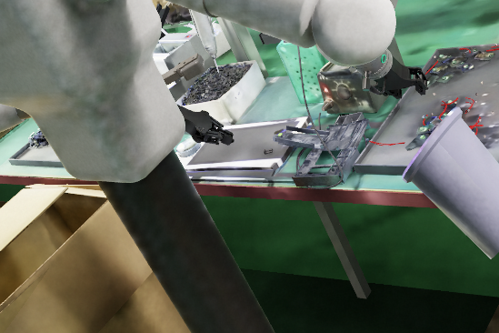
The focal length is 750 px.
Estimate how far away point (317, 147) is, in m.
1.37
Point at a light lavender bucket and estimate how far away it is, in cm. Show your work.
Location: (436, 168)
Endpoints: (445, 213), (494, 159)
Size in pixels = sqrt((494 - 445)**2 + (213 - 159)**2) = 73 px
Real size ~ 10.2 cm
Distance from the camera = focal length * real size / size in pixels = 750 * 10.2 / 73 = 104.8 cm
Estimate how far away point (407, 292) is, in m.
2.06
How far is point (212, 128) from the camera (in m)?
1.50
